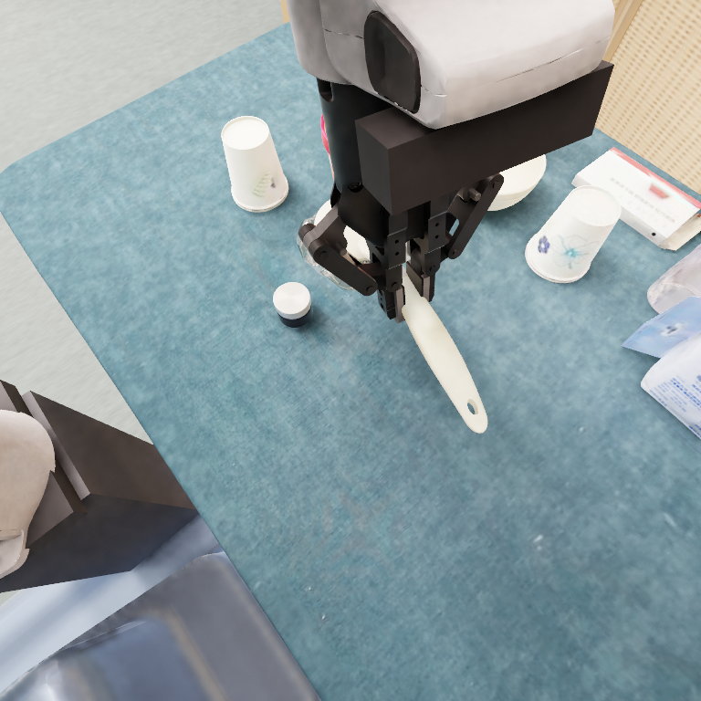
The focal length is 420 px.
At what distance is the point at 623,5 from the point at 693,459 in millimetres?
1268

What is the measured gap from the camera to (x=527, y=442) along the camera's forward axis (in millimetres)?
424

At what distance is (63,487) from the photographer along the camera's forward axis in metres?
0.396

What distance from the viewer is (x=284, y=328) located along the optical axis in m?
0.479

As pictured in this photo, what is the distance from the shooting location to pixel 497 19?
120mm

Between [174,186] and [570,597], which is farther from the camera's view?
[174,186]

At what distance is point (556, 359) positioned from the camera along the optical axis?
460mm

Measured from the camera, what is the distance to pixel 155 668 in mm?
418

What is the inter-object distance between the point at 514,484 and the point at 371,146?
364 millimetres

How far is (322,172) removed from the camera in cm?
57.2

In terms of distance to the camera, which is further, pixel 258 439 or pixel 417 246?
pixel 258 439

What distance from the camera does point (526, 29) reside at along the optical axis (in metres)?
0.119

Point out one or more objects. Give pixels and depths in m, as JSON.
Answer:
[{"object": "white paper cup", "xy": [576, 245], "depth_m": 0.447}, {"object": "white handled utensil", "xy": [423, 326], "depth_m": 0.295}]

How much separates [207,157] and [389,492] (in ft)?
1.649

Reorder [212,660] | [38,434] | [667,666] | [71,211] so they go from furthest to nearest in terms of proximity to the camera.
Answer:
[71,211] → [212,660] → [38,434] → [667,666]

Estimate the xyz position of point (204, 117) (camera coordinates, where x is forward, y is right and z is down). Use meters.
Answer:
(0.618, -0.214, -0.342)

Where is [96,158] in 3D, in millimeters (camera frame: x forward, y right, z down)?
(587, -355, -268)

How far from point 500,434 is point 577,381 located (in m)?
0.107
